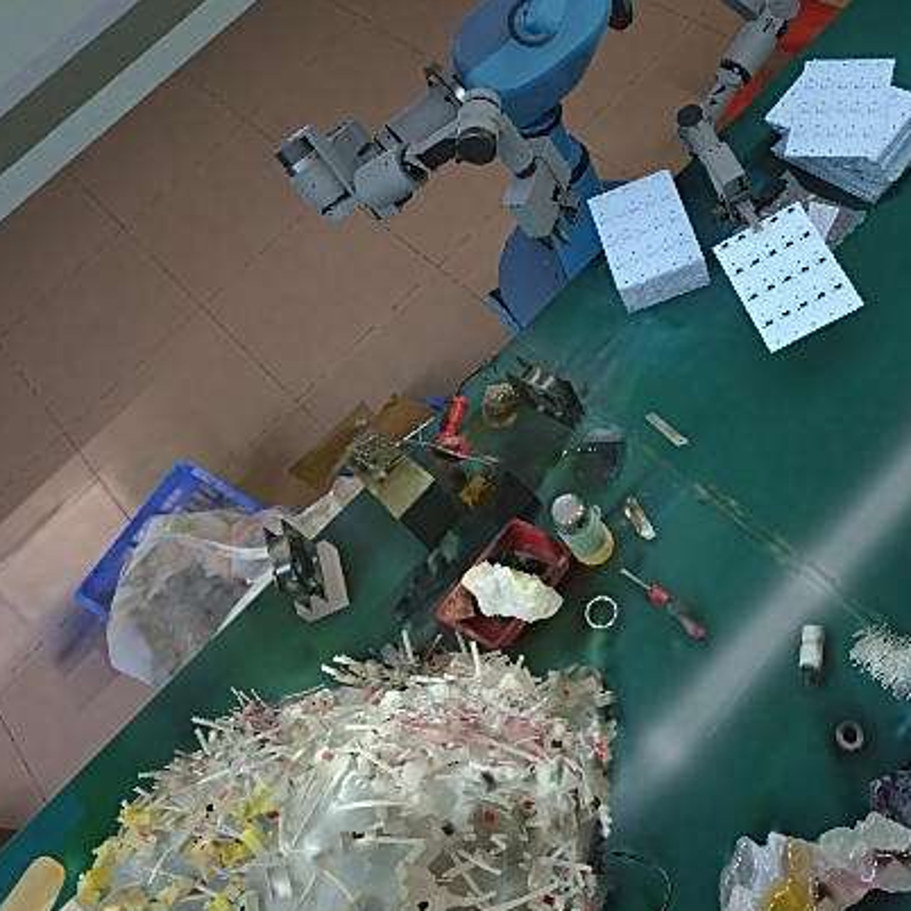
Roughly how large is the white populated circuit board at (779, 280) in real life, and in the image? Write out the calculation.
Actual size ≈ 16.7 cm
Edges: (743, 301), (831, 251)
Apparent size = √((831 − 743)² + (301 − 251)²) = 101 px
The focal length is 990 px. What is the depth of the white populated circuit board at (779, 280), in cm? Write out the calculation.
Distance = focal length × actual size ÷ apparent size = 990 × 16.7 ÷ 101 = 163.7 cm
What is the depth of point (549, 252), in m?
2.67
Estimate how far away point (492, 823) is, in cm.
136.9
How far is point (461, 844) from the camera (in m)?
1.33
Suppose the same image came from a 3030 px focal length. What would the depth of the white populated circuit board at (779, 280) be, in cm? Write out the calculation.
Distance = focal length × actual size ÷ apparent size = 3030 × 16.7 ÷ 101 = 501.0 cm
